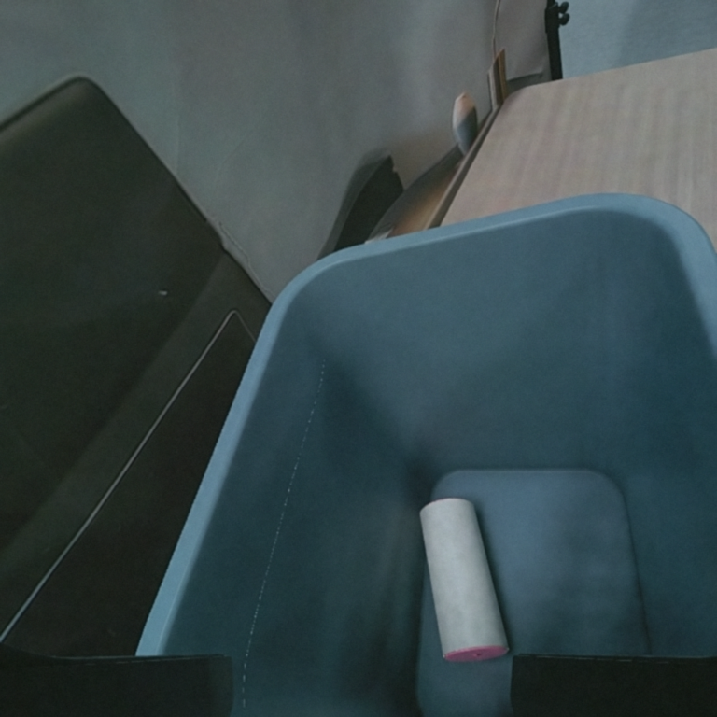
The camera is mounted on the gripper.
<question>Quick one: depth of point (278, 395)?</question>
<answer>23.4cm</answer>
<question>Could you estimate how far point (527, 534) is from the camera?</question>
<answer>35.6cm</answer>
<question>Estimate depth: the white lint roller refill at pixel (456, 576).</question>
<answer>31.7cm</answer>
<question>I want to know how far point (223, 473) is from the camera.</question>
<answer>19.4cm</answer>
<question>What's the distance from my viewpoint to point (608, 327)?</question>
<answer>24.9cm</answer>
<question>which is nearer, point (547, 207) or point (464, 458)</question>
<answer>point (547, 207)</answer>
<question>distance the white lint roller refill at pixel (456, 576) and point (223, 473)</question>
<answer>20.2cm</answer>
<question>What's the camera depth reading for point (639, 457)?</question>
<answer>27.5cm</answer>
